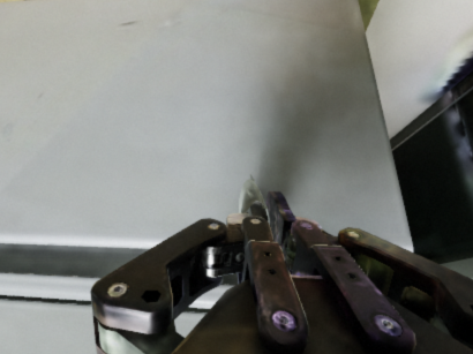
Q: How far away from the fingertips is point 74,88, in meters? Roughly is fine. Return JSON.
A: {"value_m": 0.19}
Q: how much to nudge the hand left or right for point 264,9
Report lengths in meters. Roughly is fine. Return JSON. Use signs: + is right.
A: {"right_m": 0.02}
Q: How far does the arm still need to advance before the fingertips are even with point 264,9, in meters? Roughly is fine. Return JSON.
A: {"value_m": 0.14}
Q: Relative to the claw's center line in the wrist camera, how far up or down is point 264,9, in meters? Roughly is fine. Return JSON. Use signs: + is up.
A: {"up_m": 0.12}
